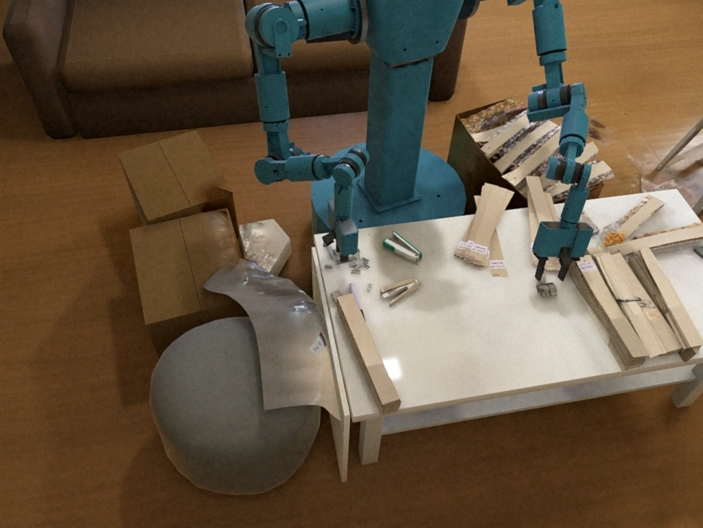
Prompt: Is the surface at (x=150, y=84) nearer to the camera than the surface at (x=238, y=320), or the other way round?
Response: surface at (x=238, y=320)

Prompt: How long would a straight line from the surface at (x=150, y=84) to the surface at (x=47, y=157) be in centimeters?
Response: 57

Prompt: how far away is the surface at (x=75, y=390) from the camera in this shot
Use centimeters.
Response: 202

Prompt: What's the spatial distance between the surface at (x=238, y=320) and the surface at (x=241, y=361) in centimeters?
Response: 15

Prompt: What's the camera's distance to the surface at (x=558, y=458) in centimeters?
Response: 192

